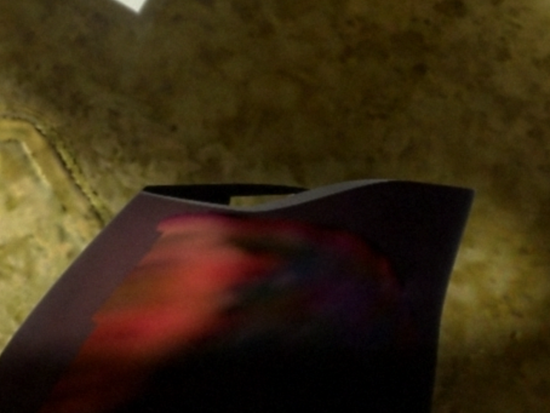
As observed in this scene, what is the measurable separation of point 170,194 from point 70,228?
3.0cm

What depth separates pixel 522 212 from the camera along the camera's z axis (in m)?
0.172

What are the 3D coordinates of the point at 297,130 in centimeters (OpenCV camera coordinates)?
(0.6, -2.3, 16.3)

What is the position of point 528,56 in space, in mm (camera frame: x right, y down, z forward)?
(75, -46, 169)

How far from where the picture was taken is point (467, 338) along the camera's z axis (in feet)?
0.570

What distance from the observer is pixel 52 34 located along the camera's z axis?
0.498 feet

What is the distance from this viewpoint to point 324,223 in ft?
0.371

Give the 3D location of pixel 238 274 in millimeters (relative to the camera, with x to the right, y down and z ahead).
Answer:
(-8, 12, 109)

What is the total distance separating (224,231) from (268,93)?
6.3cm

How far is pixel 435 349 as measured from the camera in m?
0.129

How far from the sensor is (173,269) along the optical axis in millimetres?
108

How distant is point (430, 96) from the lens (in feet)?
0.546

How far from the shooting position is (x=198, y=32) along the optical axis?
157 mm

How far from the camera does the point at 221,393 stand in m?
0.108
